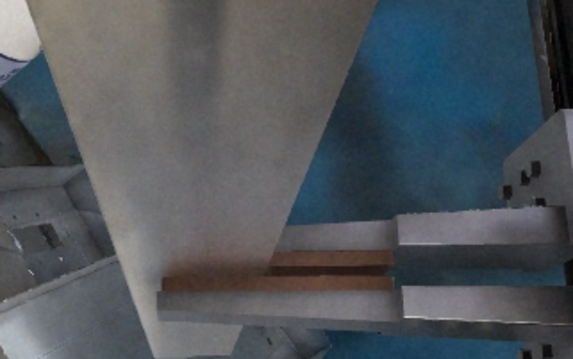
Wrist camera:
[INFO] estimated depth of the steel channel at (102, 352): 52.7 cm
[INFO] lens-to-pixel (88, 329) distance: 52.8 cm
[INFO] depth at pixel (220, 206): 14.2 cm
[INFO] front-most of pixel (331, 24), pixel (24, 159): Pixel (331, 24)
[INFO] lens-to-pixel (315, 136) distance: 11.2 cm
